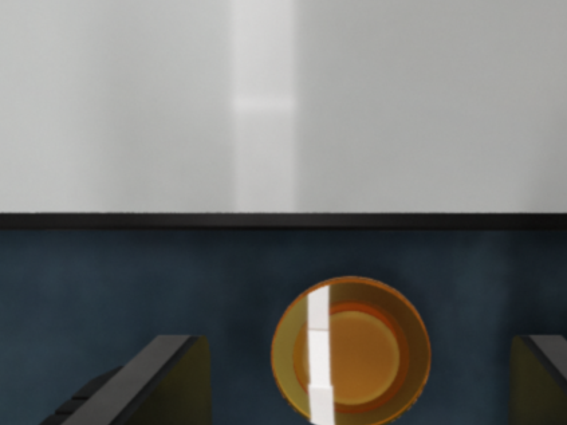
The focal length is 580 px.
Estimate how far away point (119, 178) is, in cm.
10.6
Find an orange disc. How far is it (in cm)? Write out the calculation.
Location: (342, 329)
Edges: (271, 354), (429, 354)
Apparent size = 429 - 271 = 158 px
True size: about 3.0 cm
Depth = focal length * true size / apparent size = 580 * 3.0 / 158 = 11.0 cm
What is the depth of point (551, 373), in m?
0.075
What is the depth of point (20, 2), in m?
0.103
